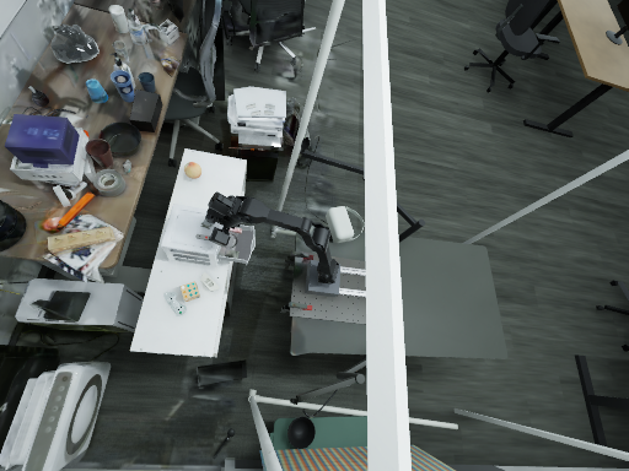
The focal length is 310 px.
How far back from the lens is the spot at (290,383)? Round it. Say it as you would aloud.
two hundred centimetres
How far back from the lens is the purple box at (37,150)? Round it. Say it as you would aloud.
one hundred seventeen centimetres
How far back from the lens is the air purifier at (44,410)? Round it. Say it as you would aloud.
one hundred twenty-nine centimetres
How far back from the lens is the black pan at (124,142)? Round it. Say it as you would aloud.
one hundred fifty-one centimetres
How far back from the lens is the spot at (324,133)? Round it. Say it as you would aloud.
two hundred eighty-two centimetres
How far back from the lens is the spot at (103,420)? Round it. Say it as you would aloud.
one hundred seventy-two centimetres
